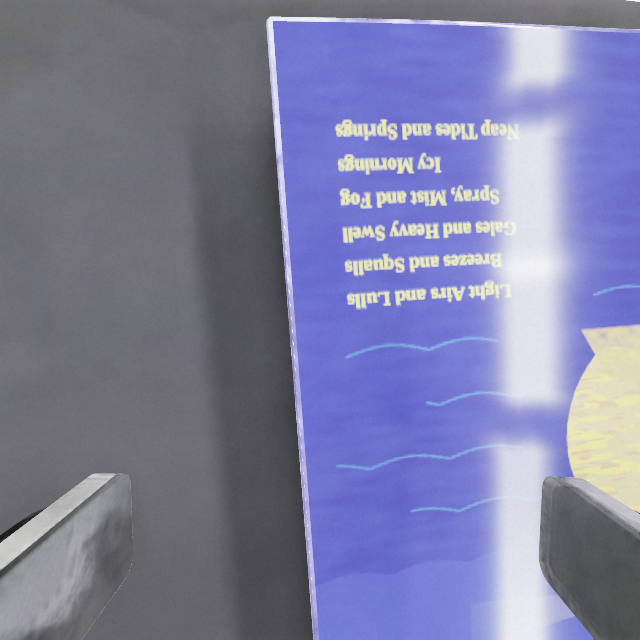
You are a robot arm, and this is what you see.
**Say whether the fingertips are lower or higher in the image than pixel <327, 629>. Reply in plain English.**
The fingertips are higher in the image.

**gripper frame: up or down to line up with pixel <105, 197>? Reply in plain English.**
To aim directly at pixel <105, 197>, the end effector must shift, in its own frame, up.

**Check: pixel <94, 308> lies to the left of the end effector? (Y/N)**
Y

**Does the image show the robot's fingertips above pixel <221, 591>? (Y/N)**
Y.

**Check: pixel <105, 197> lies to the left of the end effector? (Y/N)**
Y

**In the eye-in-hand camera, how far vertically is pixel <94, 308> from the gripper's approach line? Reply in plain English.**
In the wrist view, the vertical jog that puts the tool tip in line with pixel <94, 308> is 43 mm up.

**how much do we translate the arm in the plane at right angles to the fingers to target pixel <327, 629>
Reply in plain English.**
To face pixel <327, 629> head-on, the hand should translate 1 mm to the left and 47 mm down.

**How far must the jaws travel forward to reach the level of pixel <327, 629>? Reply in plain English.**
The fingertips would draw even with pixel <327, 629> after a forward move of 12 mm.

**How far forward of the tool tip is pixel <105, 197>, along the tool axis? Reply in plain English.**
Only counting the approach direction, pixel <105, 197> is forward of the fingertip plane by 39 mm.

